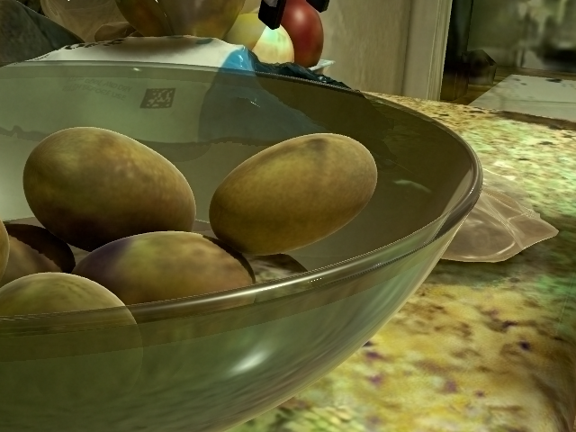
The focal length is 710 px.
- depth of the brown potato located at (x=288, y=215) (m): 0.28
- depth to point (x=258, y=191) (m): 0.28
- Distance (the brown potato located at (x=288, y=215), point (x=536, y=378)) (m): 0.13
